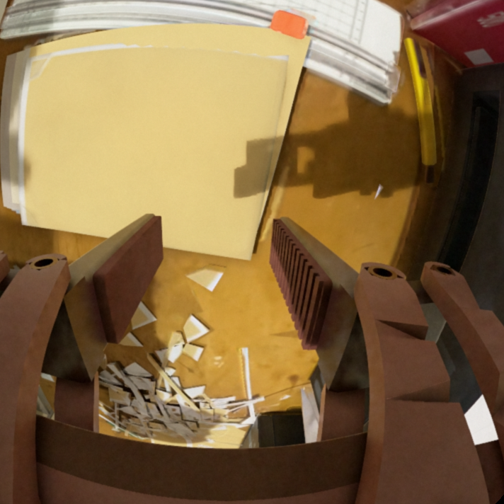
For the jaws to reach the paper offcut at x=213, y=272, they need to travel 0.5 cm to the left, 5.9 cm down and 9.1 cm forward.
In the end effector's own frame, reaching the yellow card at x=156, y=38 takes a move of 4.4 cm to the left, 12.4 cm up and 7.4 cm forward.
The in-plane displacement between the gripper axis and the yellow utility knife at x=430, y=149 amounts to 17.5 cm to the right and 5.6 cm up.
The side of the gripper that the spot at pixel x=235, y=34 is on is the right.
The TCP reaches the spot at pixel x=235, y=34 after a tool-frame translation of 1.1 cm to the right, 12.1 cm up and 6.9 cm forward.
